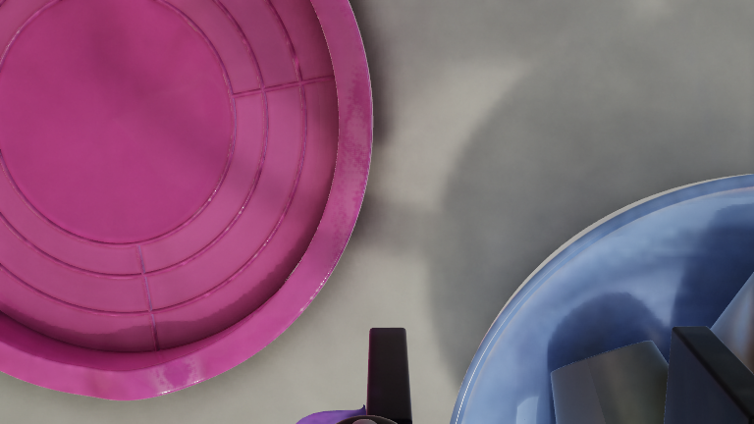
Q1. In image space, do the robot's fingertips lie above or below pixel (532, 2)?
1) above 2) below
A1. 2)

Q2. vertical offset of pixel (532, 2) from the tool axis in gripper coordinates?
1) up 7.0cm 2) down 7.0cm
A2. 1)

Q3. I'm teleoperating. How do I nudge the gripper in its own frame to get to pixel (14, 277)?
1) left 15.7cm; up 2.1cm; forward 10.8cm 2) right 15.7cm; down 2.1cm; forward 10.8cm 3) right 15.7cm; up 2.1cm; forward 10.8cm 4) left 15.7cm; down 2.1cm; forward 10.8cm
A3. 4)

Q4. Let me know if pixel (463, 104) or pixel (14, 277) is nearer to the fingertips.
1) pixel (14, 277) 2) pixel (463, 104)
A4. 2)

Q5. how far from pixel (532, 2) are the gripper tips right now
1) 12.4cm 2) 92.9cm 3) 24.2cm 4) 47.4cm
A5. 1)

